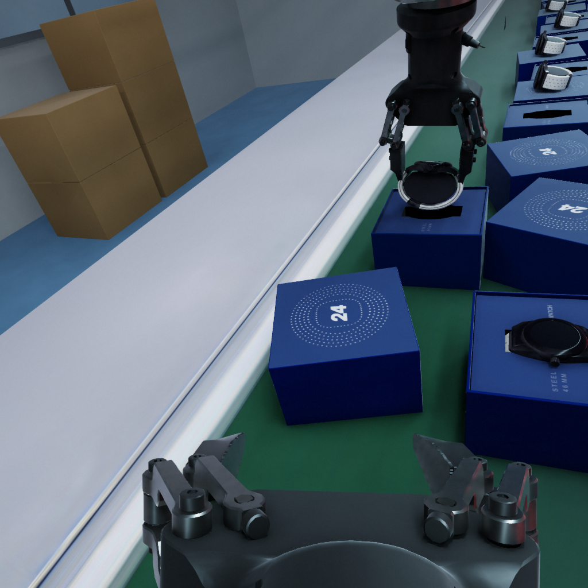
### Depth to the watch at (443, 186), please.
52.3 centimetres

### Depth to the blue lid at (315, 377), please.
38.4 centimetres

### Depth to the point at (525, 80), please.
100.1 centimetres

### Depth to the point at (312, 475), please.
37.9 centimetres

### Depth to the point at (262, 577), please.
8.8 centimetres

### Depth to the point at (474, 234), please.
48.6 centimetres

